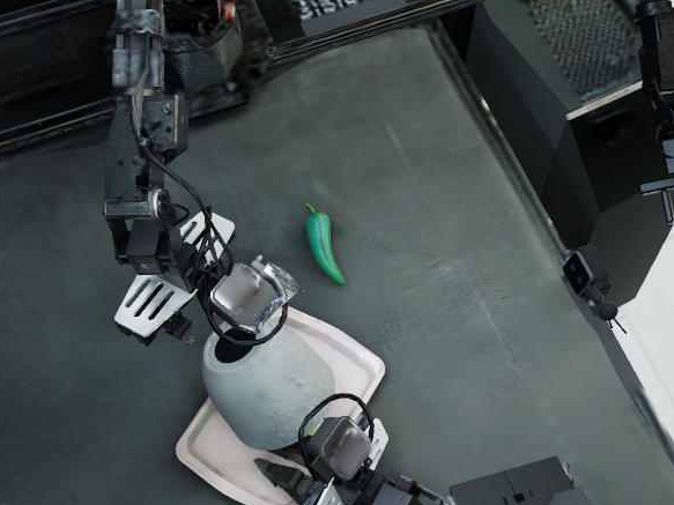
Operator: Estimate the camera's range to the green chili pepper seen at (x=321, y=236). In cm, please. Number only.
Robot: 150
Operator: In the actual world, the green chili pepper seen at (x=321, y=236) is how far from the surface at (x=469, y=369)? In cm, please. Number only.
Robot: 23
Operator: Given 200 cm, is the surface at (x=469, y=369) nearer the camera than that?
Robot: Yes
Operator: How far back from the lens is the surface at (x=335, y=96)? In cm, please. Number only.
Robot: 162
Operator: What's the depth to the surface at (x=406, y=317)? In cm, please. Number only.
Robot: 148
Operator: Not the pixel distance, the real one: how far is the surface at (x=335, y=96) from the surface at (x=341, y=370)? In cm, please. Number only.
Robot: 37
Operator: Depth to the surface at (x=287, y=125), please. In cm, please. Number only.
Robot: 160
